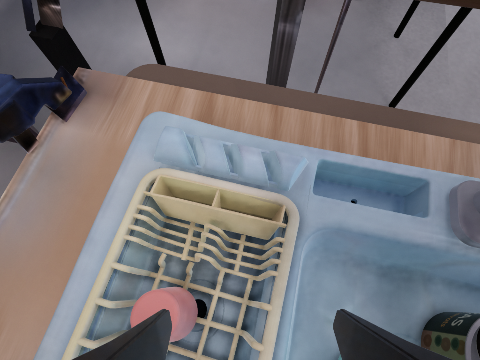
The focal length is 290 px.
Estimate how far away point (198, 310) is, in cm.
27.7
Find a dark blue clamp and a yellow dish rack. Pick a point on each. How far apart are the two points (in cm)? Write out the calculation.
Dark blue clamp: at (20, 98), depth ≈ 30.2 cm
Yellow dish rack: at (192, 197), depth ≈ 26.3 cm
Gap across the image ≈ 21.3 cm
Depth gap = 30.2 - 26.3 = 3.9 cm
Straight-line distance = sqrt(gap across the image^2 + depth gap^2) = sqrt(21.3^2 + 3.9^2) = 21.7 cm
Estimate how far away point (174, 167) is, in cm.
24.7
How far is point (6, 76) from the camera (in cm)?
30.6
